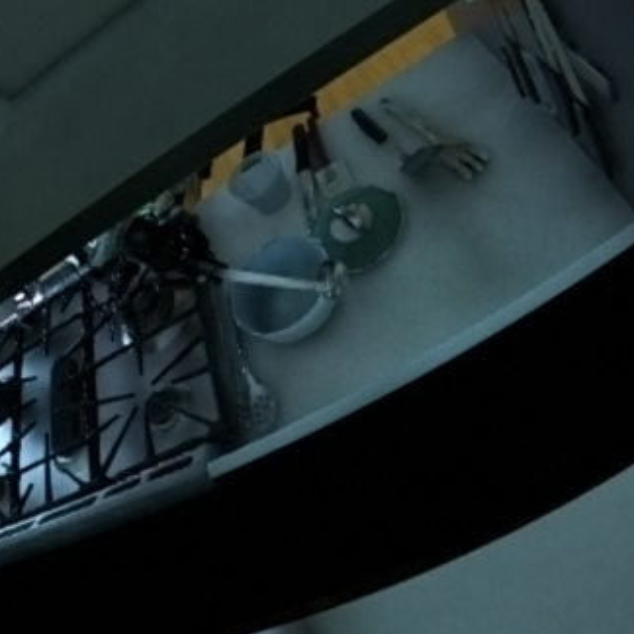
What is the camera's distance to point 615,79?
602 mm

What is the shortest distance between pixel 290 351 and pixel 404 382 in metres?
0.278

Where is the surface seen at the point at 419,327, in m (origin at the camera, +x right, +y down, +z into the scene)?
(0.148, 0.018, 0.915)

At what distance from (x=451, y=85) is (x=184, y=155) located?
80.8 centimetres

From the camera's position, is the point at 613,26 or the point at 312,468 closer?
the point at 613,26

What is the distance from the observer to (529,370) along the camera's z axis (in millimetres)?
868

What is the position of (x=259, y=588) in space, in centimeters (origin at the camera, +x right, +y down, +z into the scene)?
(-12.2, 66.5, 145.9)

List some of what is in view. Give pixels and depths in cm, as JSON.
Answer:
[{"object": "glass lid", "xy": [349, 218], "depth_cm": 99.6}]

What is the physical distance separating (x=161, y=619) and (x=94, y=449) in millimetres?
759

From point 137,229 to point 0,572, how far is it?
757 mm

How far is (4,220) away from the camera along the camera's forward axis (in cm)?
50.8

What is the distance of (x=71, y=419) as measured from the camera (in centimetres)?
116.5

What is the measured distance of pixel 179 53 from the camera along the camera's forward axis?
1.625ft

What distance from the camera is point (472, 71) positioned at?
42.84 inches

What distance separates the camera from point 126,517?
0.961 metres

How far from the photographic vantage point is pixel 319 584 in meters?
1.565

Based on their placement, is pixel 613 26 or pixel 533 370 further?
pixel 533 370

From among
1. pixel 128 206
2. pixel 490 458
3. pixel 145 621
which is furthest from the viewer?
pixel 145 621
